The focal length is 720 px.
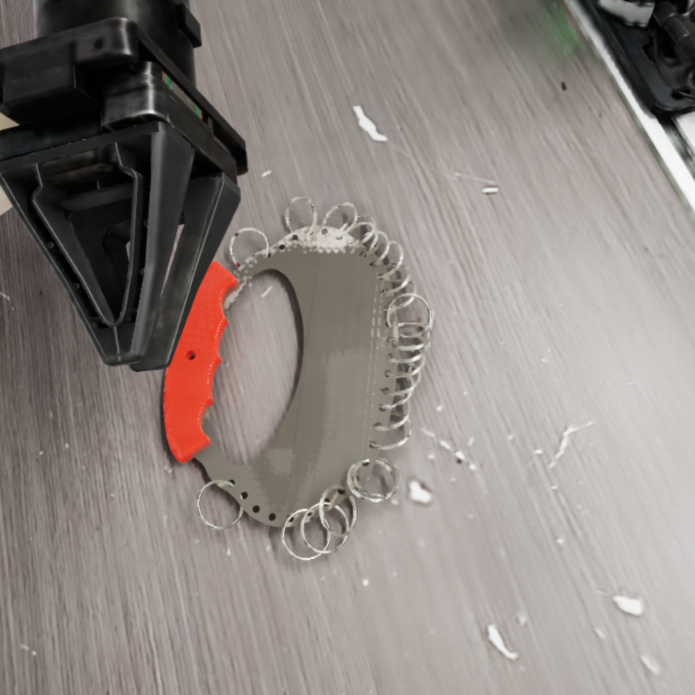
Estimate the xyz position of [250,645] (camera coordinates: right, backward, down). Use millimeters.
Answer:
(-45, -335, 139)

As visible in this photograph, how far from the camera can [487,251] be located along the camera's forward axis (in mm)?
408

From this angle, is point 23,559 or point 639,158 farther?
point 639,158

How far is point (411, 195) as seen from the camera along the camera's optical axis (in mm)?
429

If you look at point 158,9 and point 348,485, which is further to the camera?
point 348,485

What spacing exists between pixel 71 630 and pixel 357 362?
192 mm

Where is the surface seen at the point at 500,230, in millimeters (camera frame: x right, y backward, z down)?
(88, -413, -67)

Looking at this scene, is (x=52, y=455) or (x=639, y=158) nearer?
(x=52, y=455)

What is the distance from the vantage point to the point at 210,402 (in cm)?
38.1

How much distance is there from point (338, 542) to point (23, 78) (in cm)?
24.1

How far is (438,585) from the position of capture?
0.34 meters

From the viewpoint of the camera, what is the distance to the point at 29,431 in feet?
1.28

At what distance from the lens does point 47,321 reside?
0.42m

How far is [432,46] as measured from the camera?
0.47 meters

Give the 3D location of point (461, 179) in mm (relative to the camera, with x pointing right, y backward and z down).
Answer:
(68, -430, -101)

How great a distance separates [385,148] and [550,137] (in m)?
0.10

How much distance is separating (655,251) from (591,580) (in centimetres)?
18.3

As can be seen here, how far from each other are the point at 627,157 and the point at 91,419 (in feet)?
1.12

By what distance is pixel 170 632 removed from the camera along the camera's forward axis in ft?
1.12

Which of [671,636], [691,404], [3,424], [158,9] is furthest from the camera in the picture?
[3,424]

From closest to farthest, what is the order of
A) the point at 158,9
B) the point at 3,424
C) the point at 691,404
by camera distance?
the point at 158,9 < the point at 691,404 < the point at 3,424

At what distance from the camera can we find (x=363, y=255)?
1.325ft

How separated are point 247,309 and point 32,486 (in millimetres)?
148
